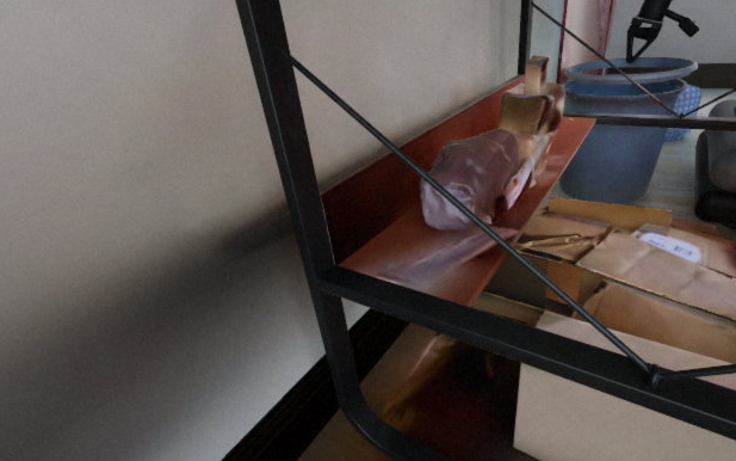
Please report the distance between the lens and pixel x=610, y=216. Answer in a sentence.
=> I'd estimate 691 mm.
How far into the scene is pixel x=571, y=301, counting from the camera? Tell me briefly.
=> Estimated at 257 mm.
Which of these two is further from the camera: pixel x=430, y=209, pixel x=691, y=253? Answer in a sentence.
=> I'd go with pixel x=691, y=253.
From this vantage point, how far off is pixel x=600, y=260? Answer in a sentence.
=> The camera is 591 mm from pixel x=600, y=260.
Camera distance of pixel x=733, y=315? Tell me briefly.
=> 463 mm.
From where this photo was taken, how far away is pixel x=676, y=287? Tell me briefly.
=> Around 521 mm.
